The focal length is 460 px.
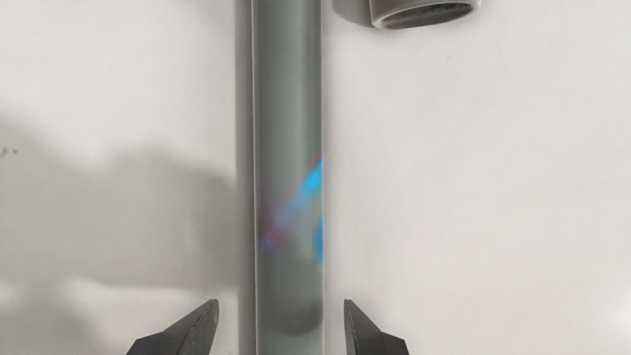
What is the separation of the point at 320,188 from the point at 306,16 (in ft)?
0.166

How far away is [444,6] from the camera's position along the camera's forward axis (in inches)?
5.68

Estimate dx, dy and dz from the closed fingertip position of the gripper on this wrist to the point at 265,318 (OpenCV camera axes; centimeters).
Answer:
(-0.4, 0.2, -0.4)

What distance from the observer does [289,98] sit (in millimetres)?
134

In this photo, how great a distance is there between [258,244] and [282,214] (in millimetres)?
13

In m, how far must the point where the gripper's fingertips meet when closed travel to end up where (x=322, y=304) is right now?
0.013

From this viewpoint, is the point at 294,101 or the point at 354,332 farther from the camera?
the point at 294,101

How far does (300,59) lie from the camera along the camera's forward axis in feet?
0.440

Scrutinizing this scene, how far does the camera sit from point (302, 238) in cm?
13.7

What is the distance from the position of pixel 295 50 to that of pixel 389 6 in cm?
2.9

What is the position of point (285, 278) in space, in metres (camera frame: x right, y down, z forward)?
(-0.009, 0.030, 0.136)

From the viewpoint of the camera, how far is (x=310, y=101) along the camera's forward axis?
0.136 m

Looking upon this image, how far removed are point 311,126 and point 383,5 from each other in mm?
39

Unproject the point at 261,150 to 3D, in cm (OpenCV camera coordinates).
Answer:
(-1.6, -0.8, 13.8)

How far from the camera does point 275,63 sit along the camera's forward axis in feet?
0.438

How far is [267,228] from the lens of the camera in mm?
137

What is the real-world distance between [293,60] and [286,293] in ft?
0.222

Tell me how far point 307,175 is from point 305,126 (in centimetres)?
1.4

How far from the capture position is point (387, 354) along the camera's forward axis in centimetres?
10.2

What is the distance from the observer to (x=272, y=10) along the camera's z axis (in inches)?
5.24

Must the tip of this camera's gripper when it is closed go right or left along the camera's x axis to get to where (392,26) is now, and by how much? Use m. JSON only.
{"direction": "right", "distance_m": 0.035}

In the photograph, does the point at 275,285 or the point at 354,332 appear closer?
the point at 354,332

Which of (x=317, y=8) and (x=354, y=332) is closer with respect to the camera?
(x=354, y=332)

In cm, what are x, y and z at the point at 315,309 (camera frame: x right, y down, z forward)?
(0.0, 4.0, 14.1)
